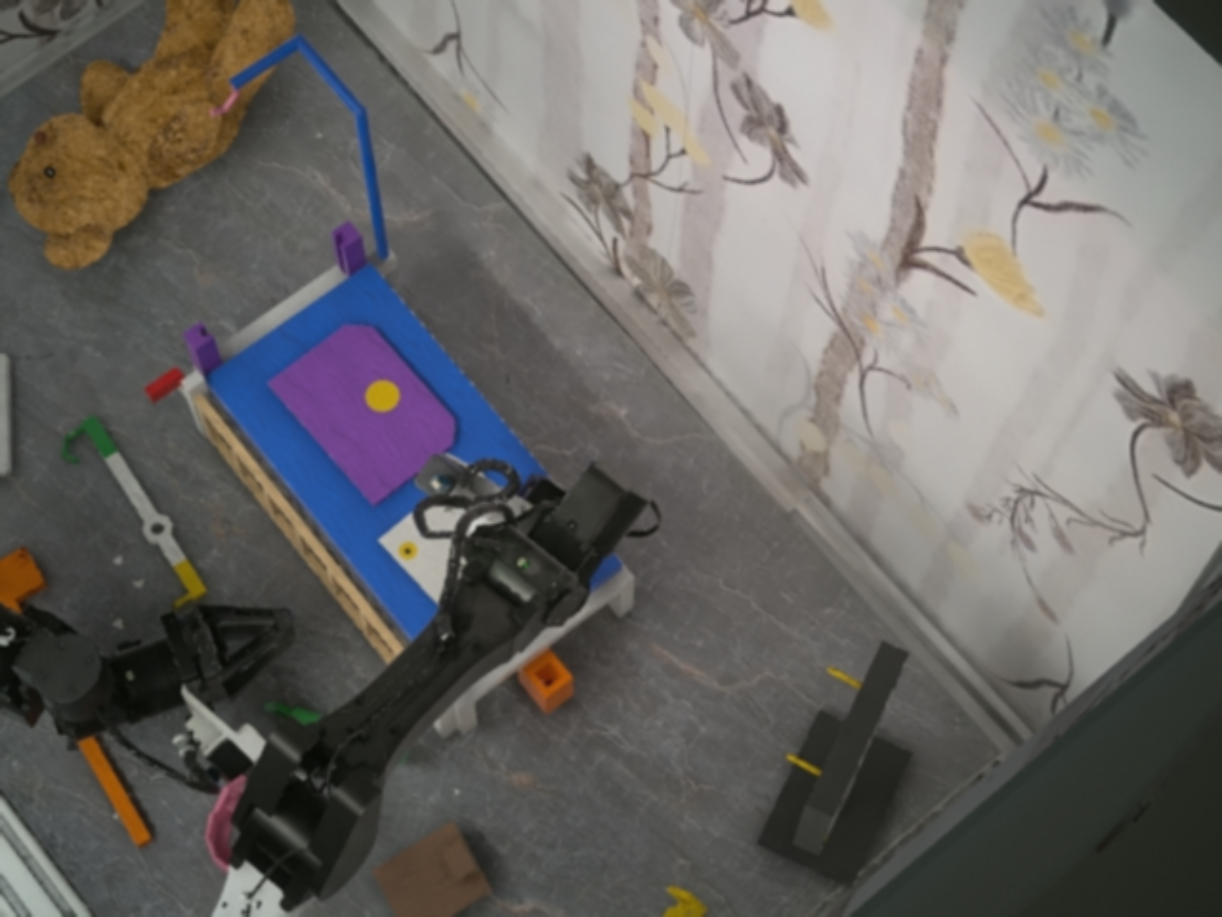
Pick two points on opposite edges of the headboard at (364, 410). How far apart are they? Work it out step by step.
Physical size: about 10.5 cm
Edges: (322, 447), (411, 370)
Size in pixels = sqrt((411 - 322)^2 + (447 - 370)^2) = 118 px
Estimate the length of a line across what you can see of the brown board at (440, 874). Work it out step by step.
Physical size: about 8.5 cm
Edges: (391, 905), (473, 855)
Size in pixels = sqrt((473 - 391)^2 + (905 - 855)^2) = 96 px
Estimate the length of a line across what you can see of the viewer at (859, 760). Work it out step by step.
Physical size: about 8.9 cm
Edges: (807, 737), (900, 779)
Size in pixels = sqrt((900 - 807)^2 + (779 - 737)^2) = 102 px
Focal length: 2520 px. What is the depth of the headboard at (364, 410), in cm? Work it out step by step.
Depth = focal length * physical size / size in pixels = 2520 * 10.5 / 118 = 224.2 cm
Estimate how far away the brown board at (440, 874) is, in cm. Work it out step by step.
Depth = focal length * physical size / size in pixels = 2520 * 8.5 / 96 = 223.1 cm
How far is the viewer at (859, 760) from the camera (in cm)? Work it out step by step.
Depth = focal length * physical size / size in pixels = 2520 * 8.9 / 102 = 219.9 cm
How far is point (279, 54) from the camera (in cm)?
207.5
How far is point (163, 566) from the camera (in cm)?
227.8
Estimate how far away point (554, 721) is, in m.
2.228
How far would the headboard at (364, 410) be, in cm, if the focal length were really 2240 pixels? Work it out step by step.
Depth = focal length * physical size / size in pixels = 2240 * 10.5 / 118 = 199.3 cm
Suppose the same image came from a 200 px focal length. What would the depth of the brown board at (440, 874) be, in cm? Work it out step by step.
Depth = focal length * physical size / size in pixels = 200 * 8.5 / 96 = 17.7 cm
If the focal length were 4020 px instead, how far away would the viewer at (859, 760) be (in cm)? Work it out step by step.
Depth = focal length * physical size / size in pixels = 4020 * 8.9 / 102 = 350.8 cm
